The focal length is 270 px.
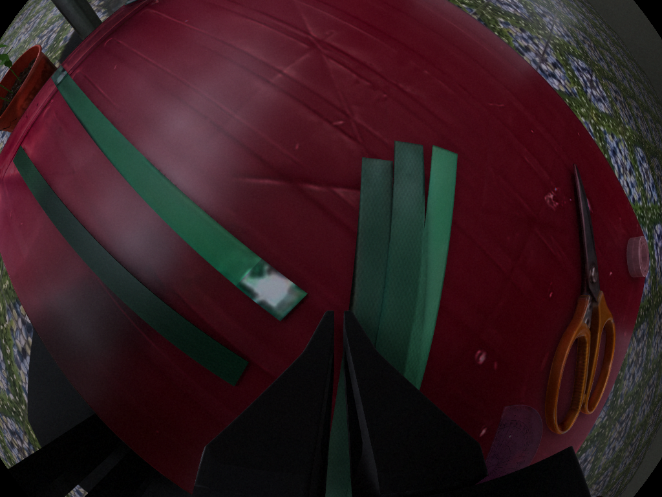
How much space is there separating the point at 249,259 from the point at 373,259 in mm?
57

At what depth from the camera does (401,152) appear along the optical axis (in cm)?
13.1

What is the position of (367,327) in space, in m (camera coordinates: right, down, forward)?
(0.017, 0.036, 0.120)

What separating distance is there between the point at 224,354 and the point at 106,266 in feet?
0.26

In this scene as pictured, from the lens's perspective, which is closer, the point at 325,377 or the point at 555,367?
the point at 325,377

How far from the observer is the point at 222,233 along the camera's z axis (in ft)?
0.39

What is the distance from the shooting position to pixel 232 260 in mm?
117

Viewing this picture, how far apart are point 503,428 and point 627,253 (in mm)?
217

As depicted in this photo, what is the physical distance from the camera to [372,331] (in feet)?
0.40

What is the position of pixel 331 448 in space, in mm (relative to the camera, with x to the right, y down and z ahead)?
(0, 103, 113)

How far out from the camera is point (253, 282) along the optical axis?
0.12 m

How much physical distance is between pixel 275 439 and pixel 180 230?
0.11 meters

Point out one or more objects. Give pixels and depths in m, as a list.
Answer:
- green strip [372, 244]: 0.124 m
- orange handled scissors [589, 346]: 0.124 m
- tape roll [635, 261]: 0.140 m

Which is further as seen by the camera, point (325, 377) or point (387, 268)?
point (387, 268)

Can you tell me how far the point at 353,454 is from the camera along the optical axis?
72 millimetres

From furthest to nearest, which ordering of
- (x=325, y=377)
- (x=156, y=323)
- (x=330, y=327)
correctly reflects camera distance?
(x=156, y=323), (x=330, y=327), (x=325, y=377)

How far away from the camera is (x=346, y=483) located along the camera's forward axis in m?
0.11

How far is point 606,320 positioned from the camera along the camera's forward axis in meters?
0.13
